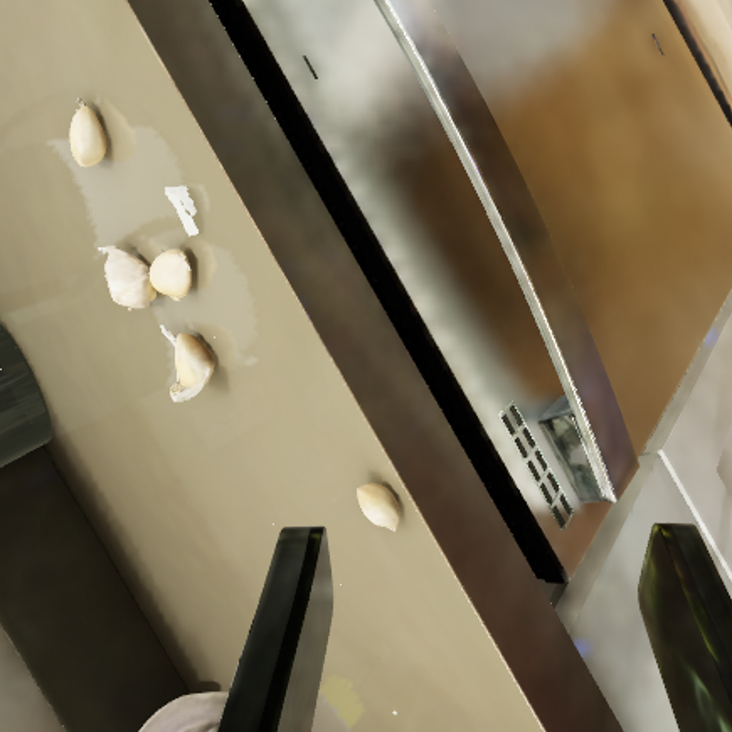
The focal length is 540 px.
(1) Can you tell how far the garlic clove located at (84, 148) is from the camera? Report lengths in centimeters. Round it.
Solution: Around 28 centimeters.
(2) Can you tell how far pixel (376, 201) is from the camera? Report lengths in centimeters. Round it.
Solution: Around 28 centimeters.
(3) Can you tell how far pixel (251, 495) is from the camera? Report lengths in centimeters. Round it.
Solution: Around 36 centimeters.
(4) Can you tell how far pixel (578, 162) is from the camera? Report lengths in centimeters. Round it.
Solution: Around 41 centimeters.
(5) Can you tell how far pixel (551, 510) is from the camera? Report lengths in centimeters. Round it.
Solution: Around 30 centimeters.
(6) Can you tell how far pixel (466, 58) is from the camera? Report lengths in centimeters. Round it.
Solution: Around 36 centimeters.
